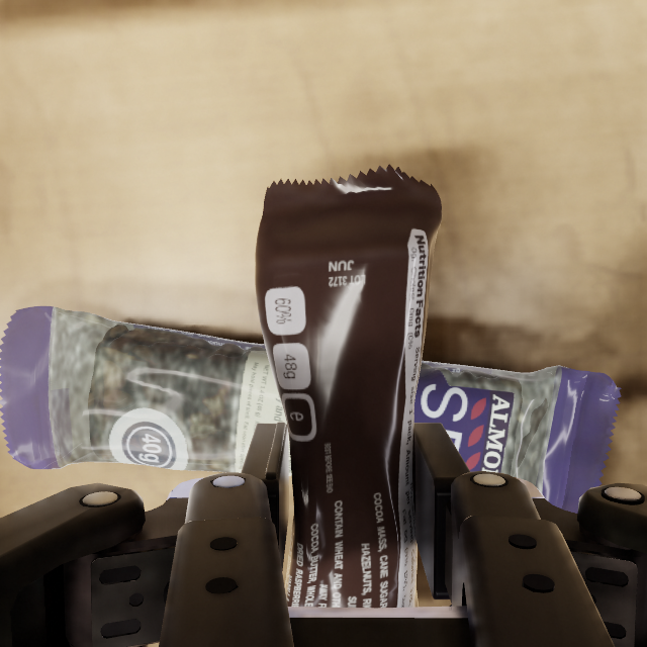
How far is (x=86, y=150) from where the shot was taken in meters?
0.178

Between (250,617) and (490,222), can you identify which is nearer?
(250,617)

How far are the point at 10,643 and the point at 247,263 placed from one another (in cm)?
11.7

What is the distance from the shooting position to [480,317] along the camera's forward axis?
0.186 meters

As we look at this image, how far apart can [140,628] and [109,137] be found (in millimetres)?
127

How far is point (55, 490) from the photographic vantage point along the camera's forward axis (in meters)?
0.192

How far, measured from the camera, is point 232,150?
0.178m

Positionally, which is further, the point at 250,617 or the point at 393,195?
the point at 393,195

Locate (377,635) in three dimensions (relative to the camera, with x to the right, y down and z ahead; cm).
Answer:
(0.6, 3.3, 7.1)

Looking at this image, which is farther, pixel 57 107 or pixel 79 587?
pixel 57 107

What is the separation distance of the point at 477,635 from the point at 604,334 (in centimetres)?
14.4

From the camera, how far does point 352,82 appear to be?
0.176 metres

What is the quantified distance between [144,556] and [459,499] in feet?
0.151

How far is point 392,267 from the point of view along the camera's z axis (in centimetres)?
12.4

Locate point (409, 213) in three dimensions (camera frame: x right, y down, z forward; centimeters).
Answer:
(1.7, -2.1, 12.9)

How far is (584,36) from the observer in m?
0.175

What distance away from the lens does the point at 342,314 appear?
12.4cm

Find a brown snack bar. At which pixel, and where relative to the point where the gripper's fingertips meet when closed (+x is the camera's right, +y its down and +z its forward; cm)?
(337, 325), offset (-0.3, -3.2, -2.7)
